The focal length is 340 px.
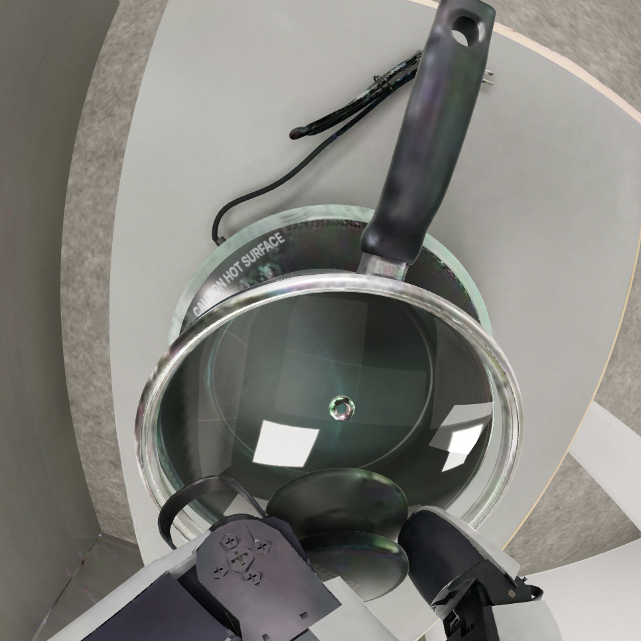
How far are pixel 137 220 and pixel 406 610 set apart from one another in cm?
76.8

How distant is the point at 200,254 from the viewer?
0.948ft

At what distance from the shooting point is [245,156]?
0.875ft

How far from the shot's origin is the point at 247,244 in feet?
0.719

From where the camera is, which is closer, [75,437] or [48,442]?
[48,442]

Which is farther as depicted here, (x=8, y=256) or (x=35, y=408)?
(x=35, y=408)

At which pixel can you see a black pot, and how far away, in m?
(427, 171), 0.122 m

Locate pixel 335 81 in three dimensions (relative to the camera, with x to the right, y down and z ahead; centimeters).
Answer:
(1.4, -21.4, 24.9)

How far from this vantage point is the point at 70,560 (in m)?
1.057

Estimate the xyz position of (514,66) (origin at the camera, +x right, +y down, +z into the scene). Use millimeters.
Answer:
(203, -265, 238)

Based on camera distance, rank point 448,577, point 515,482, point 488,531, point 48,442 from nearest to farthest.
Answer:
1. point 448,577
2. point 515,482
3. point 488,531
4. point 48,442

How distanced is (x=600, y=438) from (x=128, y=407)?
38.47 inches

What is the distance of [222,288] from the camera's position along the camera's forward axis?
227mm

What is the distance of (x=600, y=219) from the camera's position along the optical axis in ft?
0.920

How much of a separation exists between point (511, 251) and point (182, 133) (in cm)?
33.4

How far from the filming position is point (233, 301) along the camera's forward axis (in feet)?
0.380

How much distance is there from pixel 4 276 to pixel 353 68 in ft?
3.785

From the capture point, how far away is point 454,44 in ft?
0.328
